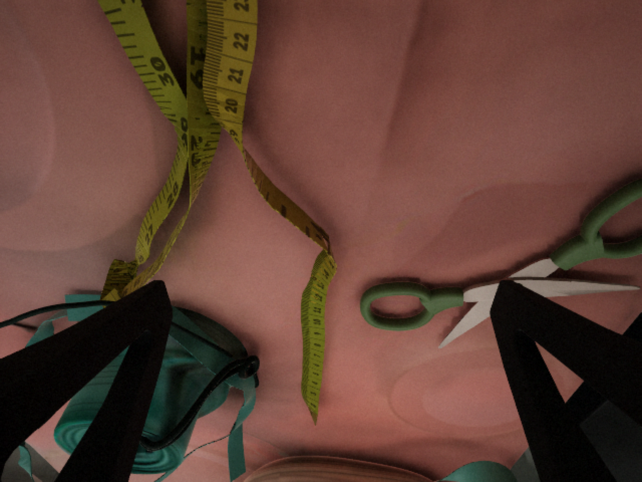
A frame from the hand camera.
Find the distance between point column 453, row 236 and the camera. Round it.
7 in
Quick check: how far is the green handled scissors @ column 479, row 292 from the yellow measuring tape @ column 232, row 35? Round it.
6 in
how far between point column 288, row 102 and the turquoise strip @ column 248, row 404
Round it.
8 in
